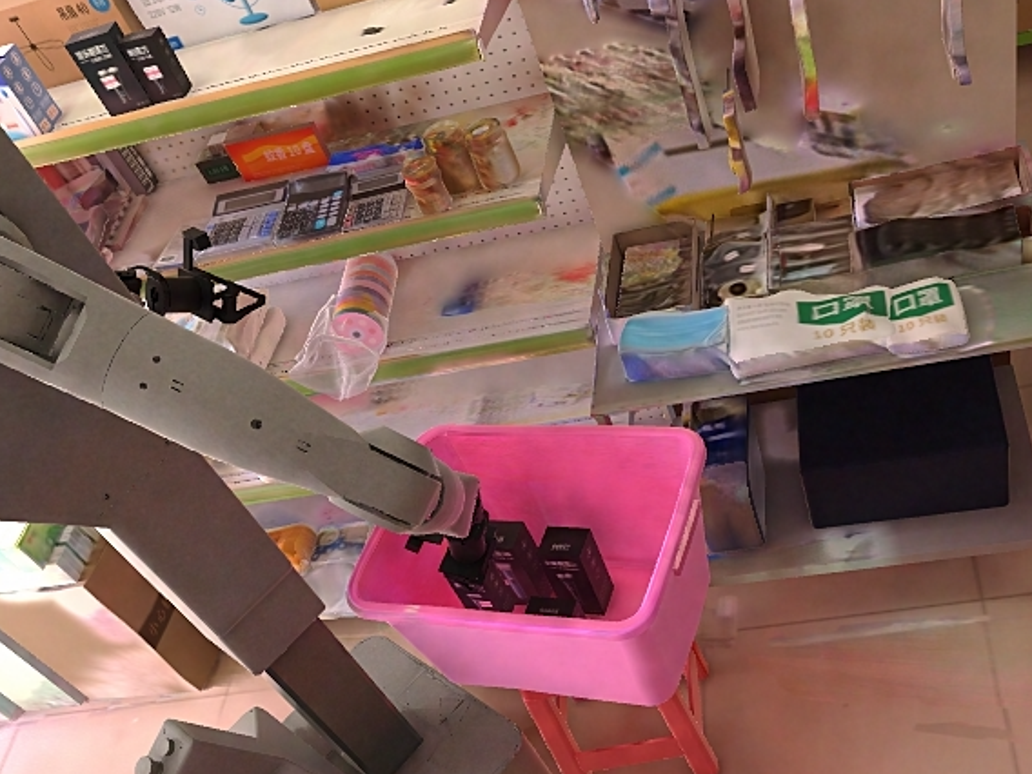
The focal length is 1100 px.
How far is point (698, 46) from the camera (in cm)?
180.9
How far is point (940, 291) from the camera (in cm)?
176.4
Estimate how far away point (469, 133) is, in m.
1.796
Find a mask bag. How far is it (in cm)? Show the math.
Position in the image: (847, 324)
Opposite edges: (730, 338), (890, 317)
Apparent size = sqrt((890 - 730)^2 + (338 - 317)^2) = 161 px
Actual size: about 25.8 cm
Depth = focal length * actual size / apparent size = 1100 * 25.8 / 161 = 176.3 cm
